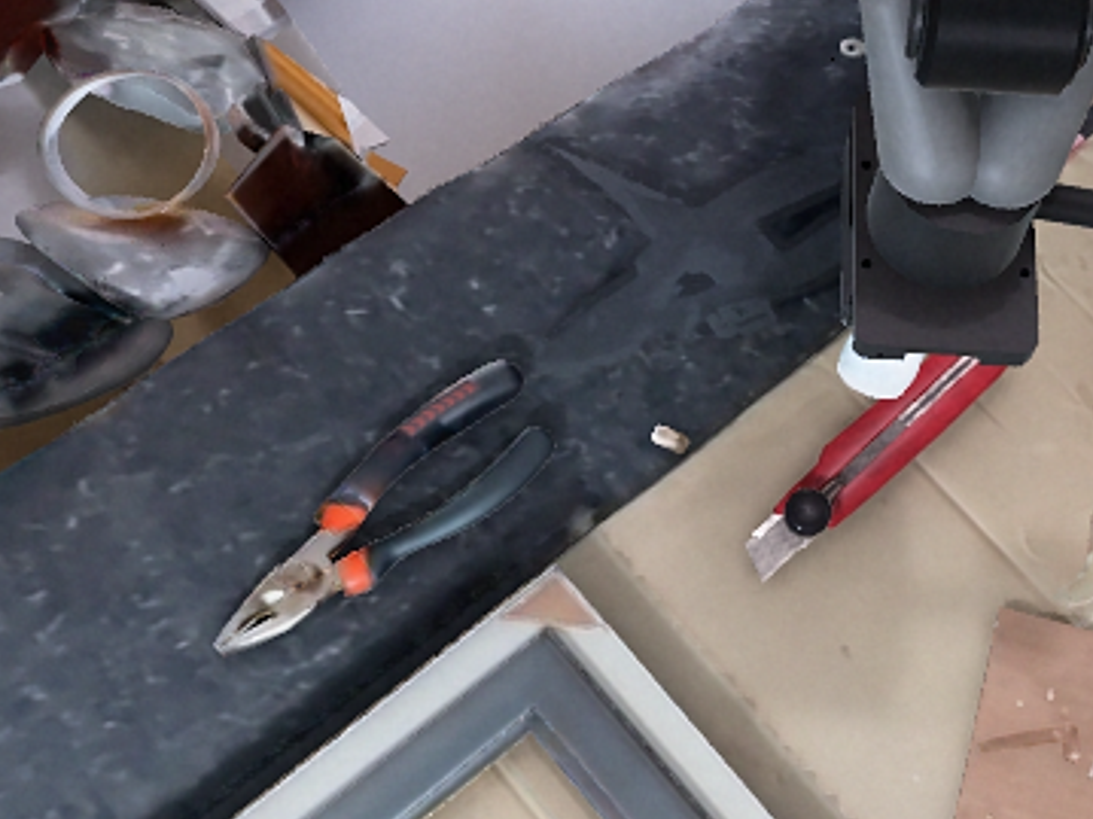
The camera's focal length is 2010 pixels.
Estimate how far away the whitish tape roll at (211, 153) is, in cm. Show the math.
Actual size ≈ 8.9 cm
Edge pixels: (37, 144), (219, 144)
Size in pixels = 219 - 37 = 182 px
Distance = focal length × actual size / size in pixels = 2010 × 8.9 / 182 = 98.3 cm
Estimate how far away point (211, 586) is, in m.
0.868
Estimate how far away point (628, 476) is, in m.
0.907
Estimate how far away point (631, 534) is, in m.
0.891
